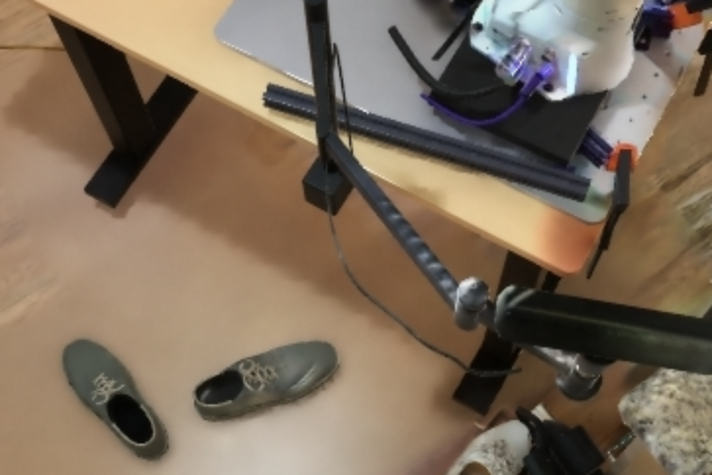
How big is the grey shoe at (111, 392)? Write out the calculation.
Actual size ≈ 30.5 cm
Endpoints: (66, 347), (168, 449)
Apparent size = √((168 - 66)² + (449 - 347)²) = 144 px
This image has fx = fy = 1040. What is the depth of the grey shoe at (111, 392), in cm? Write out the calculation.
Depth = focal length · actual size / apparent size = 1040 · 30.5 / 144 = 220.3 cm
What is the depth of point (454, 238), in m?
2.251
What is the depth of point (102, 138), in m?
2.367
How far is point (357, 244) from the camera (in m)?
2.254
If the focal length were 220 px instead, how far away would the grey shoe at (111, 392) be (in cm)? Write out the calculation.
Depth = focal length · actual size / apparent size = 220 · 30.5 / 144 = 46.6 cm
